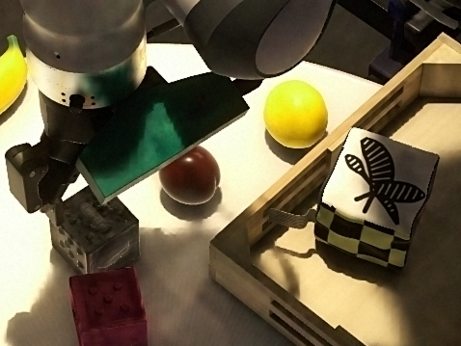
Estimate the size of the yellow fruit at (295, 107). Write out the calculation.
Actual size ≈ 5.9 cm
Endpoints: (295, 80), (295, 148)
Size in the image = 148 − 80 = 68 px
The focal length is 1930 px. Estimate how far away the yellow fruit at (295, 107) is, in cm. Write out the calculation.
Distance from the camera = focal length × actual size ÷ size in the image = 1930 × 5.9 ÷ 68 = 167.5 cm
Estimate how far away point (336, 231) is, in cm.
160.0
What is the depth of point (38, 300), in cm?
162.7
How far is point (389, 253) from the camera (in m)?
1.60
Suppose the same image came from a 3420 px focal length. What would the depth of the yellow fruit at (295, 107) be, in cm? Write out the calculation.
Distance from the camera = focal length × actual size ÷ size in the image = 3420 × 5.9 ÷ 68 = 296.7 cm
